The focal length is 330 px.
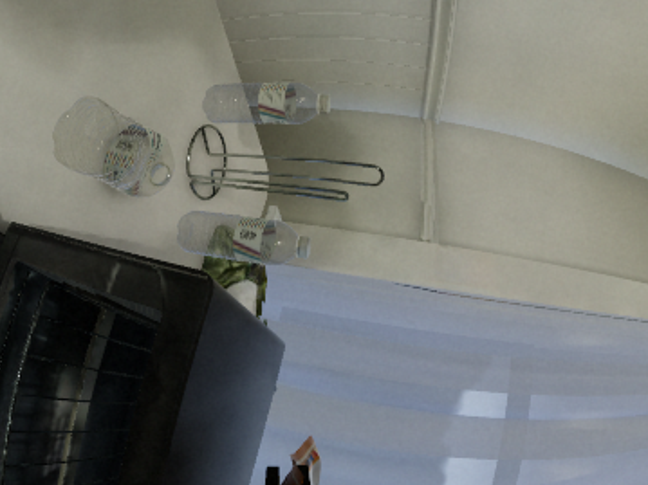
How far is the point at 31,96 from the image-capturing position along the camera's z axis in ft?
0.568

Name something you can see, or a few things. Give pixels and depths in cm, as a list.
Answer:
- empty bottle (91, 150): 18.7 cm
- water bottle (201, 235): 42.4 cm

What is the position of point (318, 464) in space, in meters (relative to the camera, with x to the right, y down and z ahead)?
(0.001, 0.154, 0.191)

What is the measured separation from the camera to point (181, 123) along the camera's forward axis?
40.8cm

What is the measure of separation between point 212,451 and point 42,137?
0.940 ft

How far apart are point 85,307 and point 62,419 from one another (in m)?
0.115

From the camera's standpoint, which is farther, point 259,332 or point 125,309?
point 259,332

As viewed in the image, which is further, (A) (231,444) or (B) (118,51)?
(B) (118,51)

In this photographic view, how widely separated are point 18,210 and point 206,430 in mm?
233

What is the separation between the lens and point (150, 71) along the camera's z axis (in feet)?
1.048

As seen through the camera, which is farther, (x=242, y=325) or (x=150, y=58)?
(x=150, y=58)

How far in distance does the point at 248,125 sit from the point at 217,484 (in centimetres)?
62.3

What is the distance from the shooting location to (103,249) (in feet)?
0.514

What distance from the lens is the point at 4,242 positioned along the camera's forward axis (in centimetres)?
15.3

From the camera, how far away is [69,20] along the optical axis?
184 millimetres

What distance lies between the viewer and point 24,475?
14.0 centimetres

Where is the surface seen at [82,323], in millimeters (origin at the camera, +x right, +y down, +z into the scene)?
(-219, 74, 233)

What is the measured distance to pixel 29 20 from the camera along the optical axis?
14.3 cm
